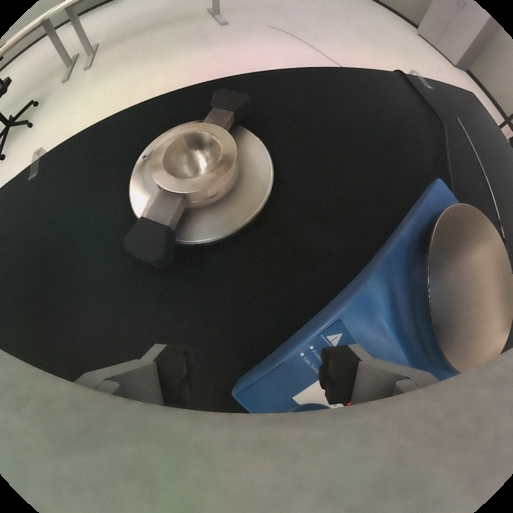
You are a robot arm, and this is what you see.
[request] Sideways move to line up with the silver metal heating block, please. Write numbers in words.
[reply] left by six centimetres
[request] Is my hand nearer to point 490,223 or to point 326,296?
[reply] point 326,296
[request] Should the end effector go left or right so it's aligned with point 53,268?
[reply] left
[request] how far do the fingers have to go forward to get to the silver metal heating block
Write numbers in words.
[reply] nine centimetres
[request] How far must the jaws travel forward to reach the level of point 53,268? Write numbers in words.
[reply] eleven centimetres
